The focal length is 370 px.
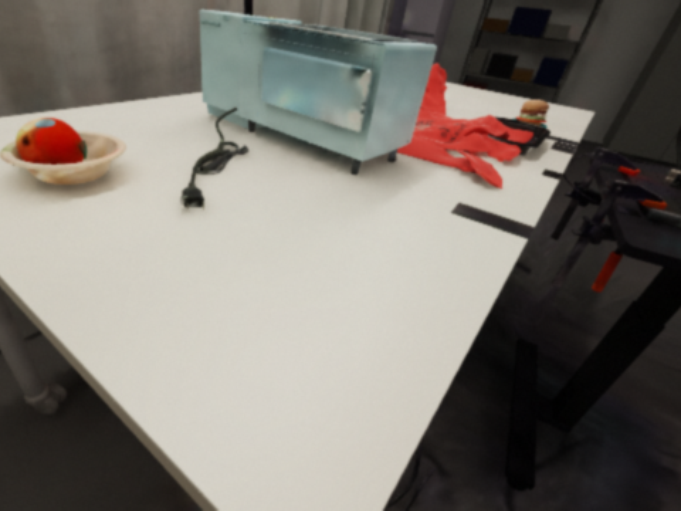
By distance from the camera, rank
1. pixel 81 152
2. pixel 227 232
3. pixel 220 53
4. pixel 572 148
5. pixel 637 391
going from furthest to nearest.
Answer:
pixel 637 391 → pixel 572 148 → pixel 220 53 → pixel 81 152 → pixel 227 232

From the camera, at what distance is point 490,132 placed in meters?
0.899

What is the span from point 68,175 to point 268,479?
0.473 metres

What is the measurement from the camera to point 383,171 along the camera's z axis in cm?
70.5

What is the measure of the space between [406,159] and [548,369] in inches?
44.35

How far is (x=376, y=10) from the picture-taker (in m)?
1.821

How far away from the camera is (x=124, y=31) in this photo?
95.5cm

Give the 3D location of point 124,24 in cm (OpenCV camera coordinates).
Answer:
(-59.8, -63.4, 94.7)

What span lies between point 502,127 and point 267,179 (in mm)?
726

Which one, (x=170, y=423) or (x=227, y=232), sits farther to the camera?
(x=227, y=232)

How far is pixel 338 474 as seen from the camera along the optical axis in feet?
0.783

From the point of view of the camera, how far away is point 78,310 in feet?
1.000

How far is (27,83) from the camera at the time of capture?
2.824 ft

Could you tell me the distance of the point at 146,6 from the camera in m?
0.961

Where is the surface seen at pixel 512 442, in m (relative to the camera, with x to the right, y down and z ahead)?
(0.469, 0.520, 1.098)

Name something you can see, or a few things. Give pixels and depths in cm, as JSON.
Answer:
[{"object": "red shirt", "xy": [473, 139], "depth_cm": 86.2}, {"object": "black grill pan", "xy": [542, 131], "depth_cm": 104.1}, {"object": "light blue toaster oven", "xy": [353, 101], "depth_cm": 58.8}, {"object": "black power cord", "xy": [190, 196], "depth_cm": 47.7}, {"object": "beige bowl", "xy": [58, 175], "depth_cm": 45.5}]

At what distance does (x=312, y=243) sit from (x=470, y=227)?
244 mm

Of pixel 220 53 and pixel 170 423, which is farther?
pixel 220 53
